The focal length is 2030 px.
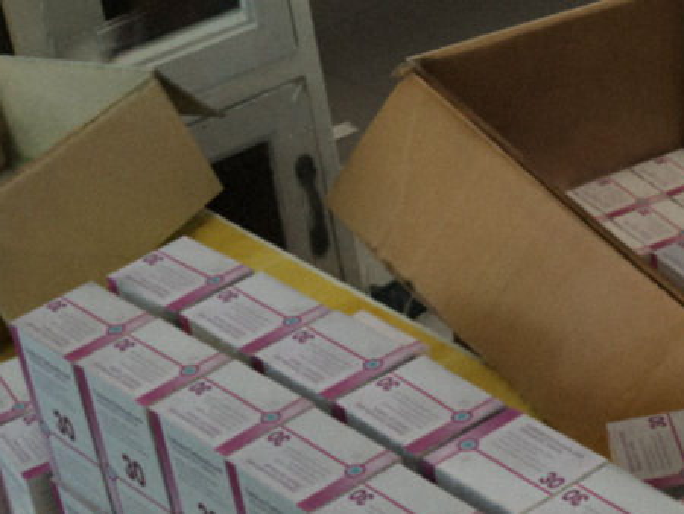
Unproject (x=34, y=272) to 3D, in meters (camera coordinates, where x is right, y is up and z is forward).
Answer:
(-0.207, -0.011, 1.365)

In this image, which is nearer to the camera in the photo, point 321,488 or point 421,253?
point 321,488

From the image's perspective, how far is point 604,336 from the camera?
1.17m

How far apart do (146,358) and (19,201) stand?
433mm

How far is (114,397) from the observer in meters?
0.95

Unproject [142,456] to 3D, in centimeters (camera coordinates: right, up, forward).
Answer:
(-9.4, -9.4, 95.2)

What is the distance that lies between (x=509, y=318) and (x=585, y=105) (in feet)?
1.16

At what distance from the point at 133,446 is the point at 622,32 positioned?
0.71 meters

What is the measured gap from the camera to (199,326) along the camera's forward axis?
980mm

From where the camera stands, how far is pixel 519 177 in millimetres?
1313

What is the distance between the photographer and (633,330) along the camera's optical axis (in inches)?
45.57

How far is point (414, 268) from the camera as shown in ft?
4.45

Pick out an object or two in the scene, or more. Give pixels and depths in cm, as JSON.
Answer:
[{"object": "empty carton", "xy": [29, 201], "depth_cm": 137.3}]

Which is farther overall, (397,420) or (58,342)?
(58,342)

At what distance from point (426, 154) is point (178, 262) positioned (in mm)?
400

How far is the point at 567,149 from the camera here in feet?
5.15

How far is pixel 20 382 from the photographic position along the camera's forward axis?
1.15 meters

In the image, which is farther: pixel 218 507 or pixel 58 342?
pixel 58 342
